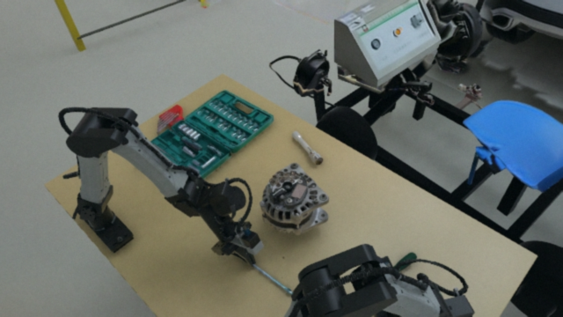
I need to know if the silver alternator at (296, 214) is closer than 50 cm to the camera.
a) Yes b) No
b)
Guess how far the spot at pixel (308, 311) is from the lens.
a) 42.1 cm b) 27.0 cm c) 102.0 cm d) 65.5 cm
d)
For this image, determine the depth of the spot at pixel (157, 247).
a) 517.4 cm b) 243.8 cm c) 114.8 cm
c)
